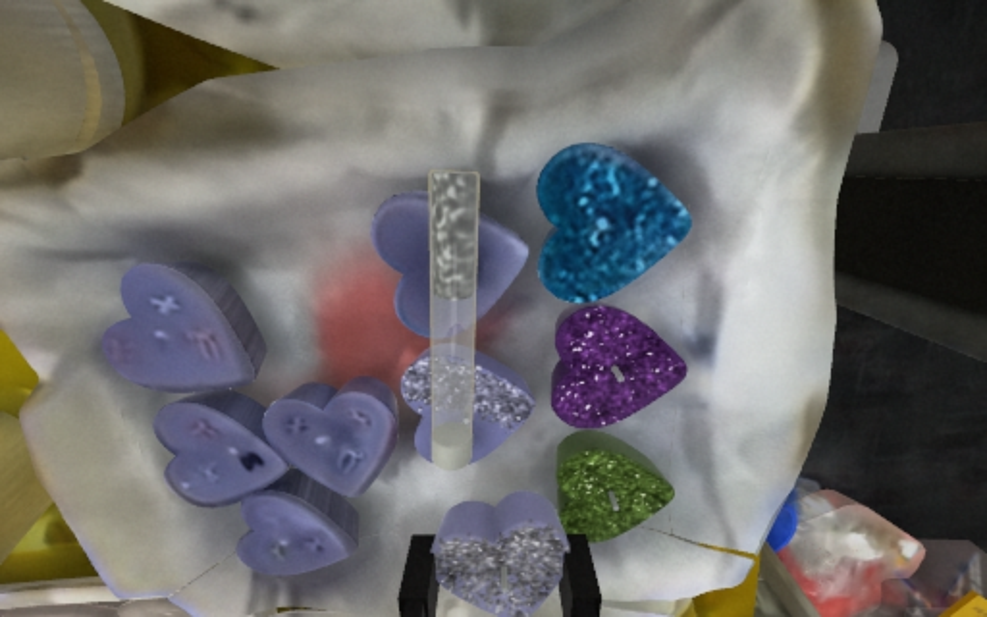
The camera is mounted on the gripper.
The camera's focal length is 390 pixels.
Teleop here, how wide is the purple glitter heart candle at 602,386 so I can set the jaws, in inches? 1.4 inches
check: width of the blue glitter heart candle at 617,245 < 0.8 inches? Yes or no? No
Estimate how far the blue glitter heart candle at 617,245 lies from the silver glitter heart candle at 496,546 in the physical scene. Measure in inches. 3.3 inches
